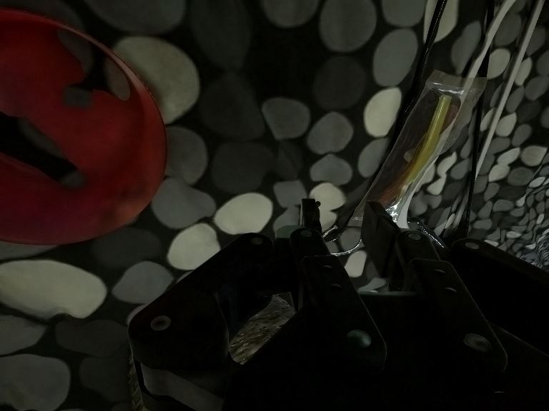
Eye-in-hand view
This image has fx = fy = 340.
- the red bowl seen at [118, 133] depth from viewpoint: 21.7 centimetres.
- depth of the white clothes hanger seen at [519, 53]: 33.2 centimetres.
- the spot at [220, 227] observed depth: 31.4 centimetres.
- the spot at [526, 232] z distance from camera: 54.0 centimetres.
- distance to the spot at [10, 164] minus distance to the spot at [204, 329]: 11.8 centimetres.
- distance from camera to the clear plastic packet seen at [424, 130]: 28.4 centimetres.
